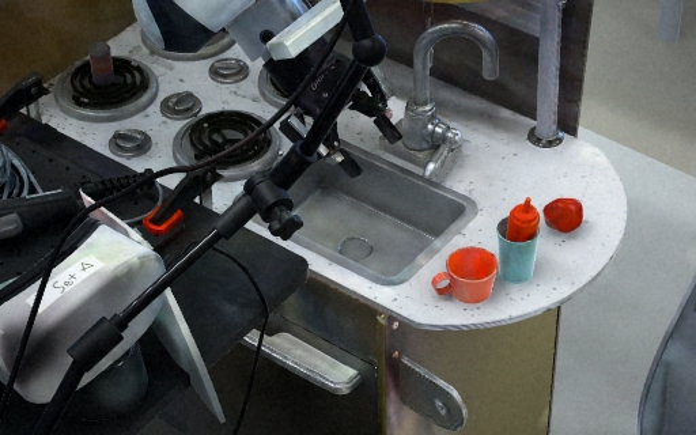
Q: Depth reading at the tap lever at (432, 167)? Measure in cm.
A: 208 cm, roughly.
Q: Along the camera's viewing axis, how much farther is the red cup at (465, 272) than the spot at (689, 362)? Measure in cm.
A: About 33 cm.
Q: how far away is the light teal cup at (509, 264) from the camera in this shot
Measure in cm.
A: 194 cm, roughly.
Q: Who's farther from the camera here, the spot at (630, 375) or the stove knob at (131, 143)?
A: The spot at (630, 375), I'd say.
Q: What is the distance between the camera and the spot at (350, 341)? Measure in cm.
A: Approximately 202 cm.
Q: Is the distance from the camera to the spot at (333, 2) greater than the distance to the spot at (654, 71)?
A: no
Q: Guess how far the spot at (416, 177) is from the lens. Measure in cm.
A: 211 cm from the camera.
